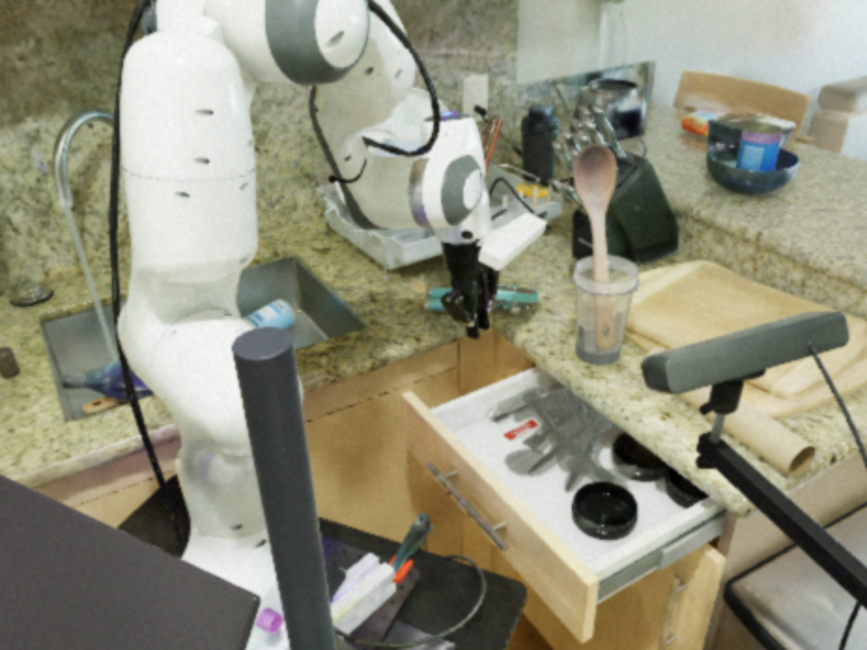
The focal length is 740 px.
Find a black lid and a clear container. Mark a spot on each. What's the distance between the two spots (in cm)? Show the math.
Black lid: pixel (602, 503), depth ~ 111.2 cm
Clear container: pixel (604, 310), depth ~ 113.8 cm
Difference across the image ~ 29.1 cm
Depth difference = 113.8 - 111.2 = 2.6 cm
Total distance = sqrt(difference across the image**2 + depth difference**2) = sqrt(29.1**2 + 2.6**2) = 29.2 cm
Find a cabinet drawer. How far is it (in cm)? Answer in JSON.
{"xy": [468, 466], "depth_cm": 108.5}
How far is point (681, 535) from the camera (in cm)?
101.5
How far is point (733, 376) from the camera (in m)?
0.551
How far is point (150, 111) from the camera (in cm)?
57.7
